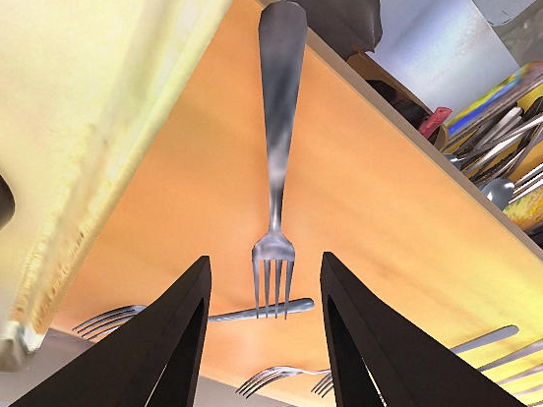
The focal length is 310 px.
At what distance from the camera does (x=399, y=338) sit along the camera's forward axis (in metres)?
0.064

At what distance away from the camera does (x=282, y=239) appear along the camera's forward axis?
6.89 inches

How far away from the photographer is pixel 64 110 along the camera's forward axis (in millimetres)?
120

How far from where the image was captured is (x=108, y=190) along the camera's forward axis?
0.132m

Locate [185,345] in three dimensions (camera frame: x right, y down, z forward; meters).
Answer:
(-0.028, 0.045, 0.098)

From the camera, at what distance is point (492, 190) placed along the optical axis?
432mm

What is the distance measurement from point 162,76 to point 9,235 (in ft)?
0.493

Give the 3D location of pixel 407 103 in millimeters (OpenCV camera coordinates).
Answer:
(135, -101, 313)

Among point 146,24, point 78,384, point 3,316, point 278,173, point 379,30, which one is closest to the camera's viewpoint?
point 78,384

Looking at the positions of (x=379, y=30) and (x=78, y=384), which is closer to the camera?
(x=78, y=384)

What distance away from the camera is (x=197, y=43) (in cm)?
9.2

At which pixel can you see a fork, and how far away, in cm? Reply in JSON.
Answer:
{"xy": [281, 73], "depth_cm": 11.1}

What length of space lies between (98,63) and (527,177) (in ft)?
1.659

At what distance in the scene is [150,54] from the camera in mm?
100

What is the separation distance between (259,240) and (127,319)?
0.469 ft

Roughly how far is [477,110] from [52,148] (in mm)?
402

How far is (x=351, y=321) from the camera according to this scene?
7.9cm

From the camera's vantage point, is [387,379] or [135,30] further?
[135,30]
